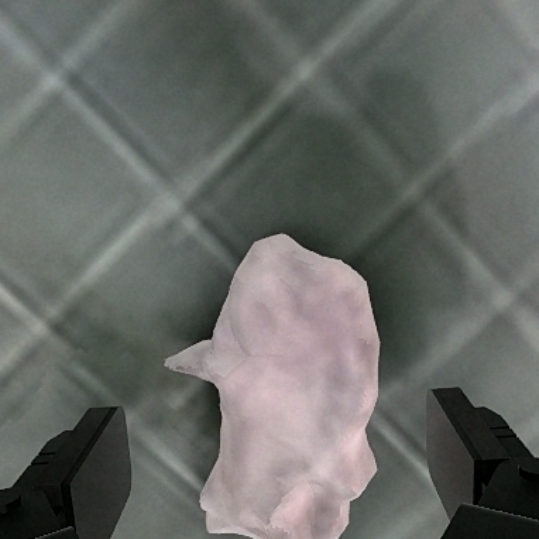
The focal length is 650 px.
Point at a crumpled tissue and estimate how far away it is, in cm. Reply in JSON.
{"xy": [295, 446], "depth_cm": 14.7}
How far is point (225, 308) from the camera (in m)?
0.15
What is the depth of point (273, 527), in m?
0.15
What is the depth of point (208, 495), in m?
0.16
